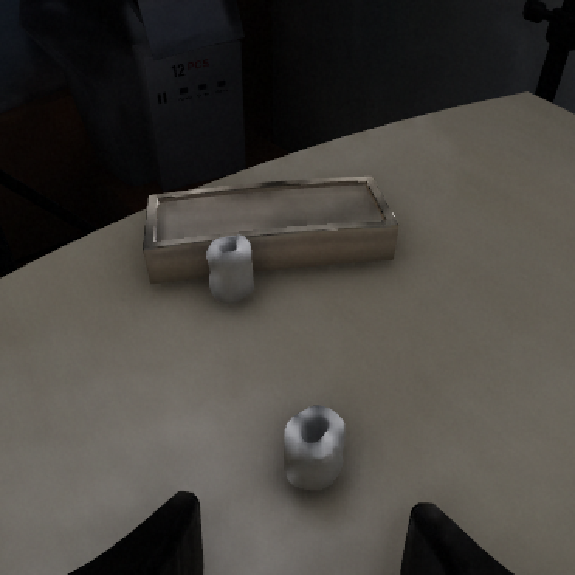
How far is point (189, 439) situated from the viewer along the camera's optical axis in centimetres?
17.6

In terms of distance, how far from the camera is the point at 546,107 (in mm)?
434

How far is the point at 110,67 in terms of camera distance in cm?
99.2

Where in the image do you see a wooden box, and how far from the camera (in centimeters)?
(327,205), 25.3 centimeters

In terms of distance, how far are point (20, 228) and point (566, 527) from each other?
1366 mm

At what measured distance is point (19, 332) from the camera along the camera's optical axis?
21.8cm

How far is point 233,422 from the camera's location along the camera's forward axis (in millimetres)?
181

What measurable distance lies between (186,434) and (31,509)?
5.9 centimetres

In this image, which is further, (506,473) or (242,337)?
(242,337)

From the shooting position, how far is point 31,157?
1184mm

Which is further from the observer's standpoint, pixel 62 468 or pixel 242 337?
pixel 242 337

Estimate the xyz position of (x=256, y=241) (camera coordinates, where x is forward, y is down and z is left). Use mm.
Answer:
(231, -20, 13)

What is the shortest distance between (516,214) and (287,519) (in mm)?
218

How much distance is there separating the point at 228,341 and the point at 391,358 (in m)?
0.063

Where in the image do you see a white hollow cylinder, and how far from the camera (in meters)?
[307,445], 0.146 meters

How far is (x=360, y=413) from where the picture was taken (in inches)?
7.22

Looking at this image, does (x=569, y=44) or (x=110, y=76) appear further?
(x=110, y=76)

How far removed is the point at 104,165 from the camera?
122.9 centimetres

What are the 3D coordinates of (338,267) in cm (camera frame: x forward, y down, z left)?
(24.5, -0.9, -2.3)
